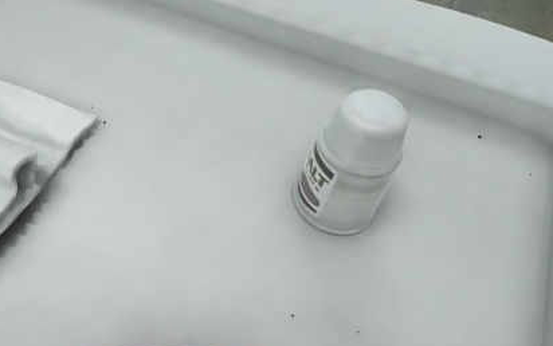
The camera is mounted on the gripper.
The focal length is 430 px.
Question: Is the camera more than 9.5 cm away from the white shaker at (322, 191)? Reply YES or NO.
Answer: YES.

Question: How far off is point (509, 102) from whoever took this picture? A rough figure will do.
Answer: 29 cm.

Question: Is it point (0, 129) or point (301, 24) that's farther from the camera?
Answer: Point (301, 24).

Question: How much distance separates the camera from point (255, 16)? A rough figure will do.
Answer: 30 cm.

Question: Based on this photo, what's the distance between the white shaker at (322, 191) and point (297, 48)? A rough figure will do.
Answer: 13 cm.

